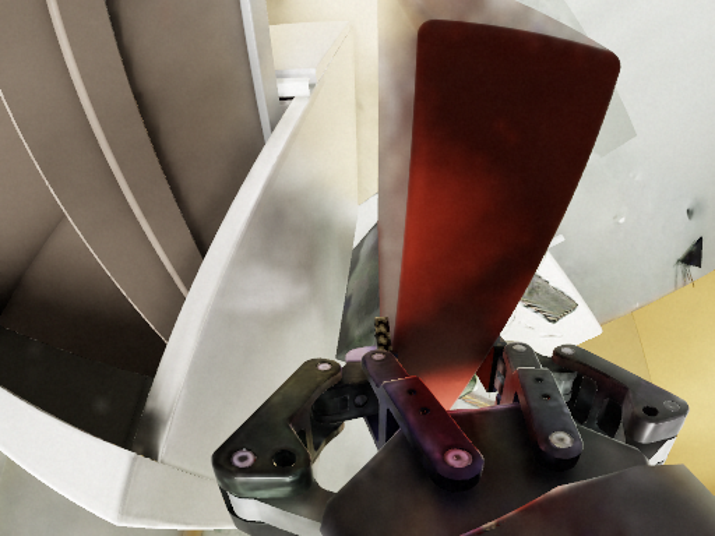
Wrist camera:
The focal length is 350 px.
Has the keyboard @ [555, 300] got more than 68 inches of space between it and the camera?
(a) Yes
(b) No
b

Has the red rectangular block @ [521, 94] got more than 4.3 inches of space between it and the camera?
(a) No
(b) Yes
a

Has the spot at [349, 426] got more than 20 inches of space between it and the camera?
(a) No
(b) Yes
b

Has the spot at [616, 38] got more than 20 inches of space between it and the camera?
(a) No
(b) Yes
b

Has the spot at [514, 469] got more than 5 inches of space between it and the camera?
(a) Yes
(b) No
b

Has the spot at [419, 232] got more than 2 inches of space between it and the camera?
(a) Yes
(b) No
a

